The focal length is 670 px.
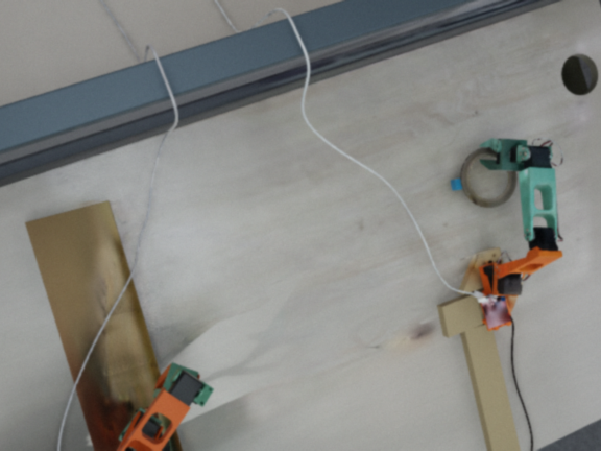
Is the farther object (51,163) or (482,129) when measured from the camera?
(482,129)

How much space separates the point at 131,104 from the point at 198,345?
1.580ft

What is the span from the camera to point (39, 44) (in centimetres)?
103.0

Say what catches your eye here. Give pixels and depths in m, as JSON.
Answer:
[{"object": "grey ring", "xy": [464, 185], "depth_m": 1.140}]

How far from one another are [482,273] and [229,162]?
0.466 meters

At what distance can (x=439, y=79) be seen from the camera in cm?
117.0

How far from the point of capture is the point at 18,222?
40.38 inches

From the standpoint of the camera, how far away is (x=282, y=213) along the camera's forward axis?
111.3 centimetres

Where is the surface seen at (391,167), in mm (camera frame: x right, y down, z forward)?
(157, -99, 1153)

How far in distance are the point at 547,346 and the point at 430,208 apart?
0.338 m

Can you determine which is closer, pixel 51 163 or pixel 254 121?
pixel 51 163

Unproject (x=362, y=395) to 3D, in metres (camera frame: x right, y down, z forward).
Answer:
(0.106, 0.289, 1.145)

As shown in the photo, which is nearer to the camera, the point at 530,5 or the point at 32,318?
the point at 32,318

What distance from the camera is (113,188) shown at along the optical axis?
1055mm

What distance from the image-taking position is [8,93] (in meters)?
1.021

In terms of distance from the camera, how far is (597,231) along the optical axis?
1.240 m

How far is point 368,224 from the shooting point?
1.145m

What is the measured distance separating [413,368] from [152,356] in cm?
44.4
